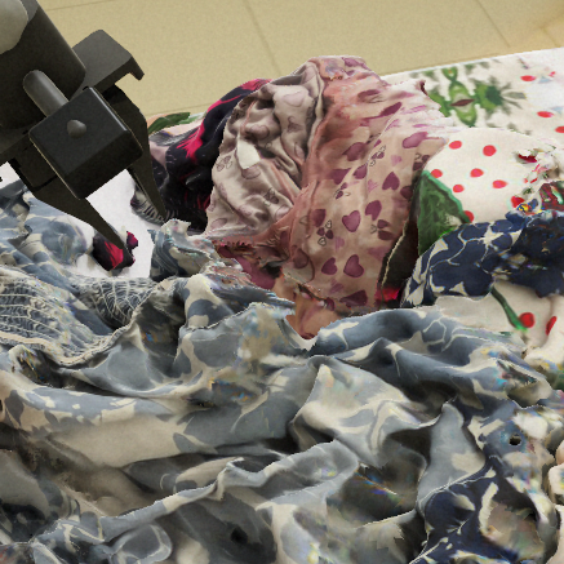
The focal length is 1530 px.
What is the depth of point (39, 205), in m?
1.14
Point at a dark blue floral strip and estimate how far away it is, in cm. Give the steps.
Location: (470, 261)
Edges: (451, 231), (491, 290)
Size in pixels = sqrt((491 - 451)^2 + (290 - 231)^2) = 71 px
Physical size ≈ 5.3 cm
Depth = focal length * physical size / size in pixels = 1530 * 5.3 / 71 = 114.2 cm
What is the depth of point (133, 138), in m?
0.77
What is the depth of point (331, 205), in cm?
114.5
